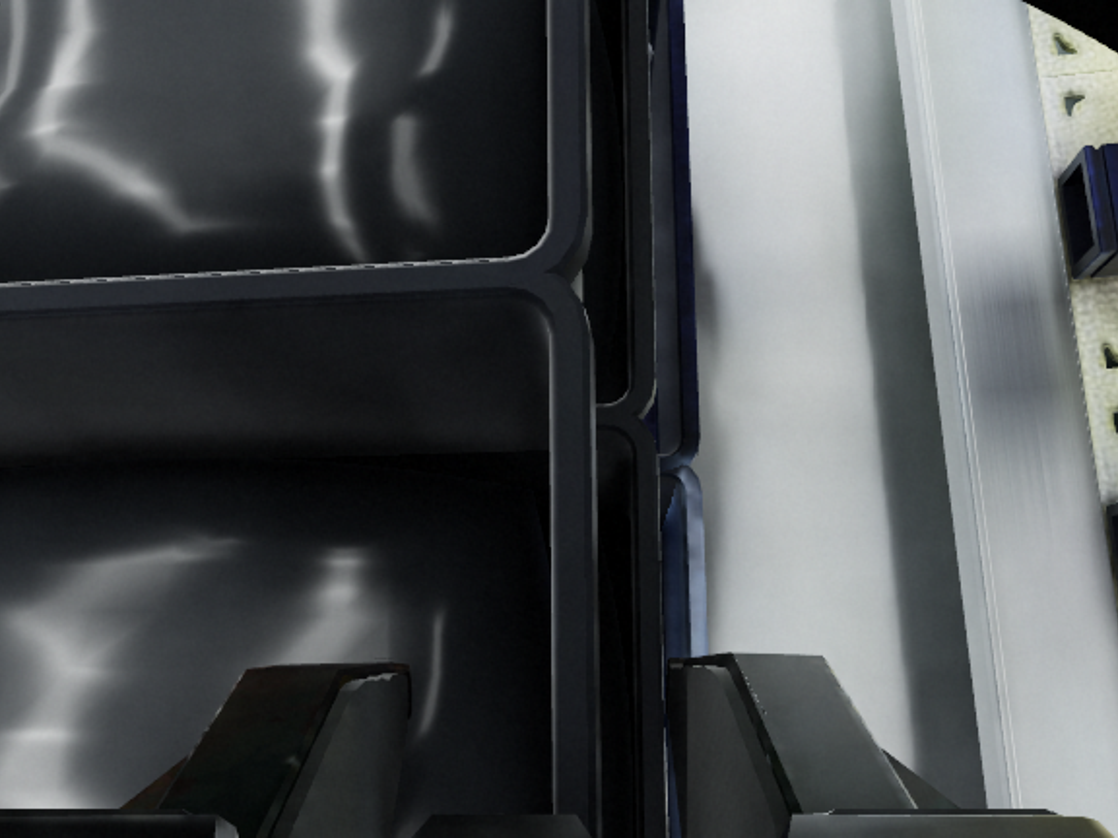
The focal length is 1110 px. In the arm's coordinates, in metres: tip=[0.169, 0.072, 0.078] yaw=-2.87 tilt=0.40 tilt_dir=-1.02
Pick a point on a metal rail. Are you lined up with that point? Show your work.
Metal rail: at (1041, 745)
Spot straight below the gripper: (573, 678)
Gap right in the image ≈ 0.075 m
Gap up in the image ≈ -0.015 m
Image right, in the arm's axes = (cos(yaw), sin(yaw)) = (cos(-2.87), sin(-2.87)) = (-0.963, -0.268)
Image up, in the arm's axes = (-sin(yaw), cos(yaw)) = (0.268, -0.963)
Move = gap right · image right + gap up · image up = 0.075 · (-0.963, -0.268) + (-0.015) · (0.268, -0.963) = (-0.076, -0.006) m
Target = tip + move = (0.169, 0.072) + (-0.076, -0.006) = (0.093, 0.066) m
Distance to move = √((-0.076)² + (-0.006)²) = 0.076 m
Lined up (within 0.02 m)? 0.076 ≥ 0.02, so no
